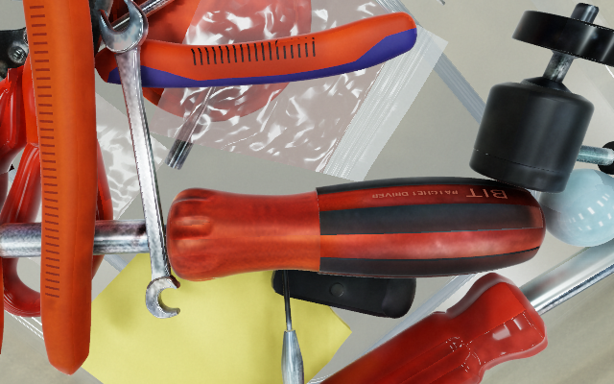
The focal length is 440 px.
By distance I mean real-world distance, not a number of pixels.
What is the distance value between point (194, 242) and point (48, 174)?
4.0 cm

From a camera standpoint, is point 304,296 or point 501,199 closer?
point 501,199

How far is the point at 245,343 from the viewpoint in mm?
158

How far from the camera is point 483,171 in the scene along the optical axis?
129mm

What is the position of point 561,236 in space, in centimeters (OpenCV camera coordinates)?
(7.9, 1.4, 13.7)

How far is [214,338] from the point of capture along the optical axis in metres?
0.157

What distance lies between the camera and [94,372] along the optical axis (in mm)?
157

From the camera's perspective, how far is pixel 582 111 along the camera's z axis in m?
0.117

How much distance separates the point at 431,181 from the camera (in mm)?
132

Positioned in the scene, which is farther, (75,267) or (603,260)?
(603,260)

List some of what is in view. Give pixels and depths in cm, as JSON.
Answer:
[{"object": "small wrench", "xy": [139, 131], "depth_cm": 12.0}, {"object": "red handled pliers", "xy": [65, 222], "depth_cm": 11.2}, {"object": "side cutter", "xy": [361, 44], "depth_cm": 11.1}]

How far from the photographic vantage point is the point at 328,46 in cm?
11.2

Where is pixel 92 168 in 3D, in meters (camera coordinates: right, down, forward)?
(-0.055, -0.006, 0.115)

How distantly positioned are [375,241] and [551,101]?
0.193ft

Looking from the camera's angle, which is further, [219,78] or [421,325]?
[421,325]

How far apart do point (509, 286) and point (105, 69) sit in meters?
0.138

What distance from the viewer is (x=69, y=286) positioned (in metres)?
0.116

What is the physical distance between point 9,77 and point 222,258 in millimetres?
77
